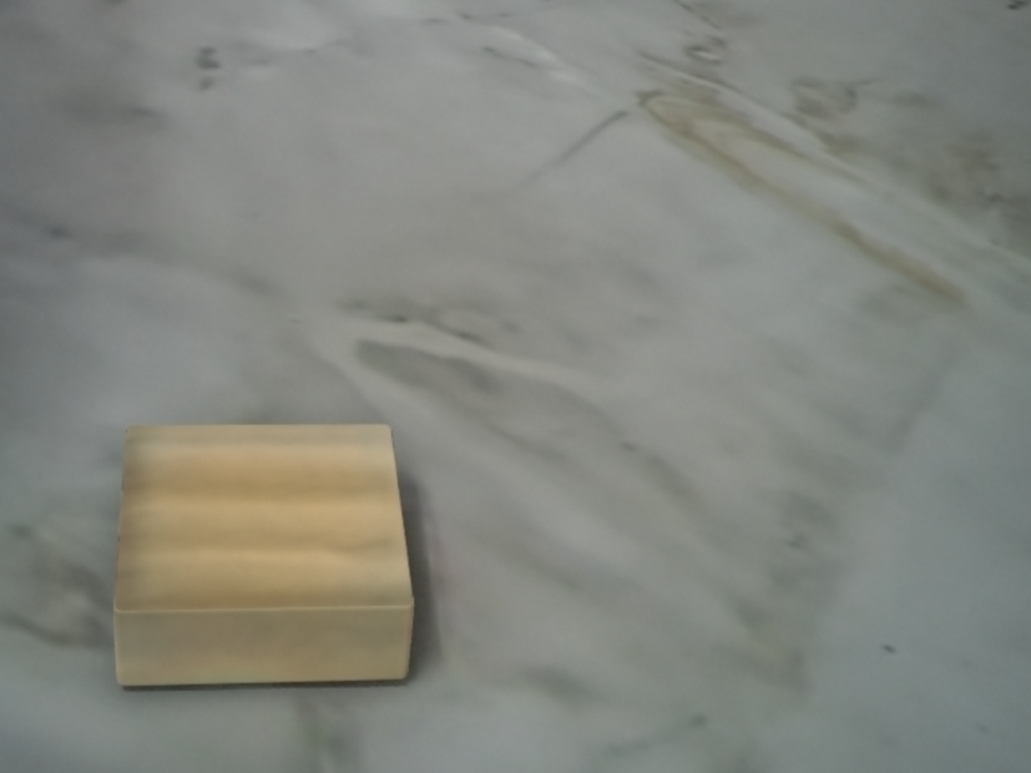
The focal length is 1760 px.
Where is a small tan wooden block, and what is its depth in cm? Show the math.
Position in the image: (193, 606)
Edge pixels: (117, 555), (407, 553)
Apparent size = sqrt((407 - 117)^2 + (555 - 553)^2) = 290 px
Physical size ≈ 3.1 cm
Distance from the camera = focal length * physical size / apparent size = 1760 * 3.1 / 290 = 18.8 cm
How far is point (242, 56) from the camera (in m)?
0.317
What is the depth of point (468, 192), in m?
0.284
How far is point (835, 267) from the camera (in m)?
0.275
